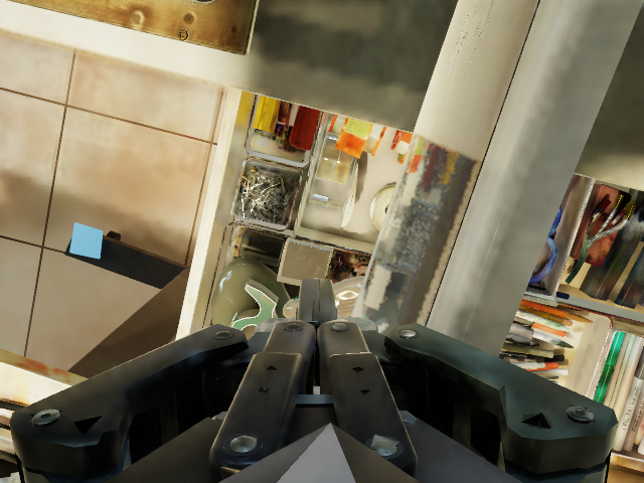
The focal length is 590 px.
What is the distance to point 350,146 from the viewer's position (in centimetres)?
63.2

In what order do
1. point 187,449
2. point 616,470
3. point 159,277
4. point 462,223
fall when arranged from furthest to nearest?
point 159,277 → point 616,470 → point 462,223 → point 187,449

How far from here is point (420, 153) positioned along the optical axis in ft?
1.14

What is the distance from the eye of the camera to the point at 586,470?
0.392 feet

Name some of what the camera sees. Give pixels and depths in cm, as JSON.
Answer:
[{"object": "pen", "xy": [517, 346], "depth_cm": 69.7}]

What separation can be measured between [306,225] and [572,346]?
0.35 meters

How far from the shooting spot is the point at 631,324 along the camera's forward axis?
0.72 m

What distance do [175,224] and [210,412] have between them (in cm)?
134.5

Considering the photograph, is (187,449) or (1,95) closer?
(187,449)

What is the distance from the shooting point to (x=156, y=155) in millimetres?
1426

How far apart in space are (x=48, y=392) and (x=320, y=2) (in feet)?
1.81

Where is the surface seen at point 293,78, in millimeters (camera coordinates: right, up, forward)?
(-24, 133, 484)

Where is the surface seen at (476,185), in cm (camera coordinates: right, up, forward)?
(6.0, 2.2, 22.7)

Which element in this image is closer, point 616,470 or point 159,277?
point 616,470

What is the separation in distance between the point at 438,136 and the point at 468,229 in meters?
0.10

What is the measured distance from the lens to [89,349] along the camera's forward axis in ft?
5.01

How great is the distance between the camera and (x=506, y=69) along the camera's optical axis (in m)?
0.23

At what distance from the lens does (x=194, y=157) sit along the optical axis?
1.42m
